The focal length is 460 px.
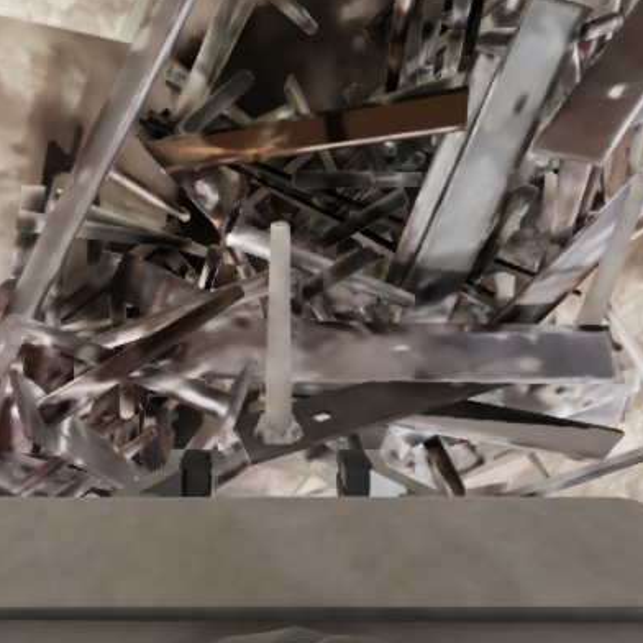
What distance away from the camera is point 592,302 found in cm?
42.2

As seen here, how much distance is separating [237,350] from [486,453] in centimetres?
37.1

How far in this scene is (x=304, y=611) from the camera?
3.71 inches

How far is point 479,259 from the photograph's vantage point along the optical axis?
17.10 inches

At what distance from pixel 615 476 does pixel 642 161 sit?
2.449 feet

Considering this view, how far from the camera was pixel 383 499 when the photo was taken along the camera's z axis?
0.13 meters

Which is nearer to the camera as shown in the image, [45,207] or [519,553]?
[519,553]

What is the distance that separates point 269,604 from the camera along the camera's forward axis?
94mm

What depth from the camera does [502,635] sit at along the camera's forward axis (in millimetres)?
96

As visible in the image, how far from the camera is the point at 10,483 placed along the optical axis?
0.45 metres

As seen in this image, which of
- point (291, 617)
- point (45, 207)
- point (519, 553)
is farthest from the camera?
point (45, 207)

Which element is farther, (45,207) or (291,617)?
(45,207)

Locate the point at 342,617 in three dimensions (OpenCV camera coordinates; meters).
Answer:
(0.002, 0.052, 0.095)

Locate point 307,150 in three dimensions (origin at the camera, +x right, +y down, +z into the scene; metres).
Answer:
(-0.012, -0.134, 0.339)

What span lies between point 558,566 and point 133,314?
15.40 inches

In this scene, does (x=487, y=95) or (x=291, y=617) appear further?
(x=487, y=95)

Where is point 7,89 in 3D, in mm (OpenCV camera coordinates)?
(-271, -200, 338)

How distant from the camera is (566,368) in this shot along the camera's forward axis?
393mm

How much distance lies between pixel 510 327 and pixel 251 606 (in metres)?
0.34

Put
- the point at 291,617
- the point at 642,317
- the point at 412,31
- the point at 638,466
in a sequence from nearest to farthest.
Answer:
the point at 291,617 < the point at 412,31 < the point at 642,317 < the point at 638,466

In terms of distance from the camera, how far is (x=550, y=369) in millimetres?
390

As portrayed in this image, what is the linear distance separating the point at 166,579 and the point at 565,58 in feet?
1.23

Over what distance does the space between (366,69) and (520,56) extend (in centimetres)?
18.1
